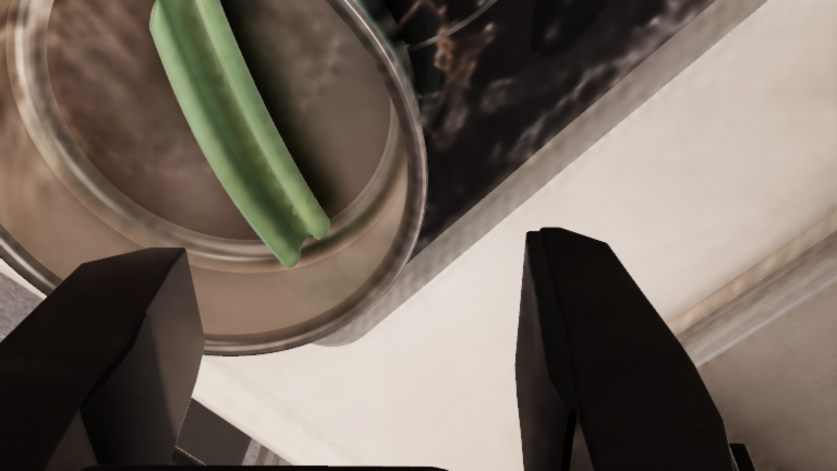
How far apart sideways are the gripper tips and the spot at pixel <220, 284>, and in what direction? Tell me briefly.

3.7 centimeters to the left or so.

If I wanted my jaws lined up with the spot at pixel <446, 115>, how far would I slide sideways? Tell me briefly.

For the spot at pixel <446, 115>: 1.5 centimeters to the right.

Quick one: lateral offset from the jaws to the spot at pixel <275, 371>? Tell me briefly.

3.0 centimeters to the left, approximately.

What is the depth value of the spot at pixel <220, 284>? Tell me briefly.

Approximately 20.2 centimeters.

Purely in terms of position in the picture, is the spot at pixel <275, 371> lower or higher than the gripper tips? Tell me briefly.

In the picture, the spot at pixel <275, 371> appears lower than the gripper tips.

